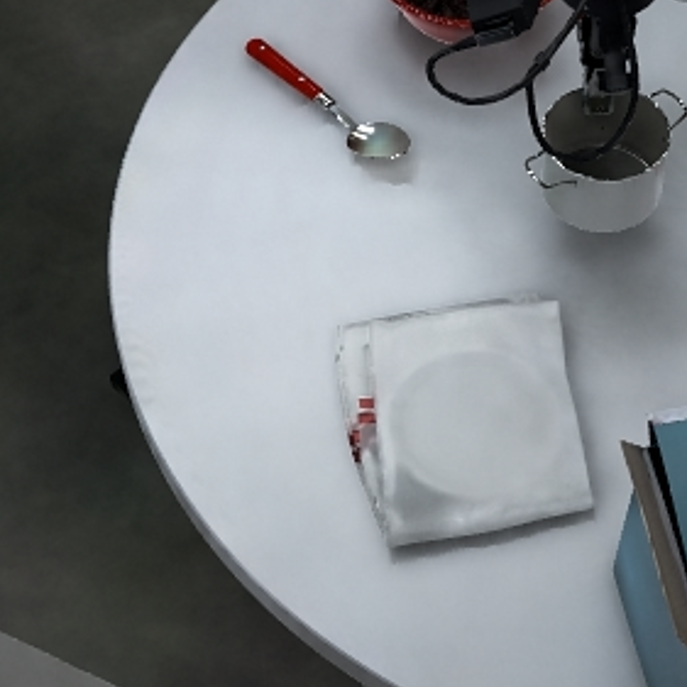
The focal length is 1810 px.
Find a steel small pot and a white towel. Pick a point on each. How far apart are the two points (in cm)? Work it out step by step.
Steel small pot: pixel (634, 179), depth ≈ 127.9 cm
White towel: pixel (487, 419), depth ≈ 125.2 cm
Gap across the image ≈ 19.8 cm
Depth gap = 127.9 − 125.2 = 2.7 cm
Total distance = √(gap across the image² + depth gap²) = √(19.8² + 2.7²) = 20.0 cm
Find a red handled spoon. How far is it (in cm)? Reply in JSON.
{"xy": [377, 138], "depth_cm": 142.7}
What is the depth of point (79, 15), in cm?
259.8
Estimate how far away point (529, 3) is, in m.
1.163
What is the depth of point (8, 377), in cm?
221.3
